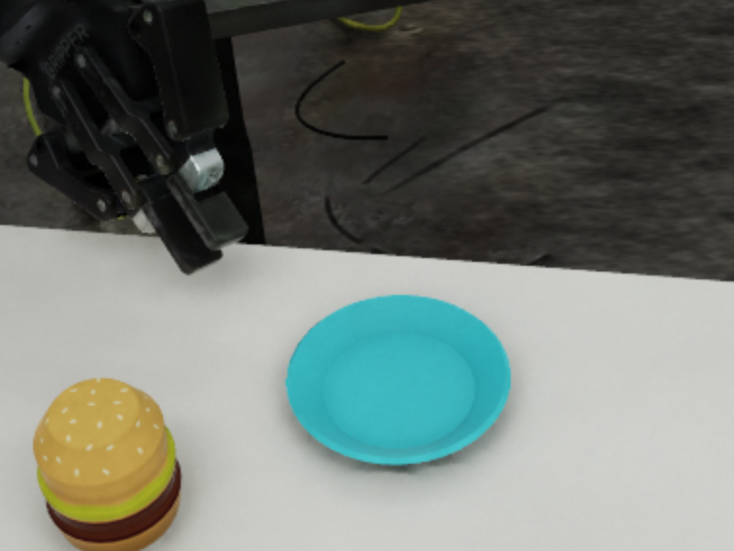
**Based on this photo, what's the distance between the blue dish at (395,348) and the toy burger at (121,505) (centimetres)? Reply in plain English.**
Looks like 14.8 centimetres.

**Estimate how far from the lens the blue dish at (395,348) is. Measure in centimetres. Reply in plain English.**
About 61.1 centimetres from the camera.

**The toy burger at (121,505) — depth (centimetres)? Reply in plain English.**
The depth is 52.1 centimetres.

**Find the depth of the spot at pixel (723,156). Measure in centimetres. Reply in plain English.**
Estimated at 195.2 centimetres.

